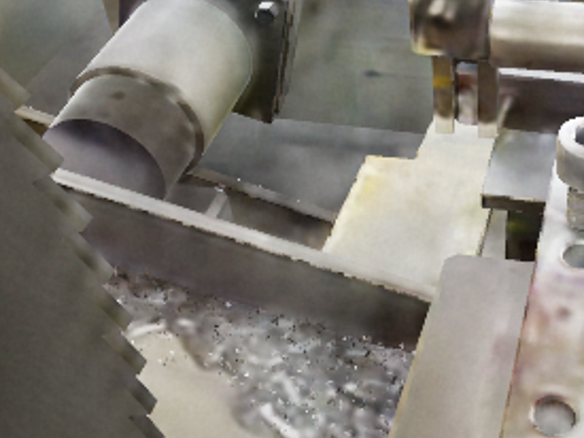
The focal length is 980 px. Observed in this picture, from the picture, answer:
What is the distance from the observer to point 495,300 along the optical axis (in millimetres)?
253

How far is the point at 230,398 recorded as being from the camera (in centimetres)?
63.1

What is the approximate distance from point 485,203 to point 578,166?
0.338m

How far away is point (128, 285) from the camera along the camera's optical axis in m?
0.680

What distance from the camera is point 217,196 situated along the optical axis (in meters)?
0.838

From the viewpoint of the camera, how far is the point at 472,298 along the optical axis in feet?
0.835

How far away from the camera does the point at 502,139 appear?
56.8 cm

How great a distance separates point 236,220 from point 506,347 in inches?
28.91

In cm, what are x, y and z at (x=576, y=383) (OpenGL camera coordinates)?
(5.5, -3.2, -18.5)

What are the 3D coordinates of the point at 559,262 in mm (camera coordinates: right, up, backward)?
(59, -10, -210)

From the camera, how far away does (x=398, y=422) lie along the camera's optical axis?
22.9cm

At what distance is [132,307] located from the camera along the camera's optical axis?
26.16 inches
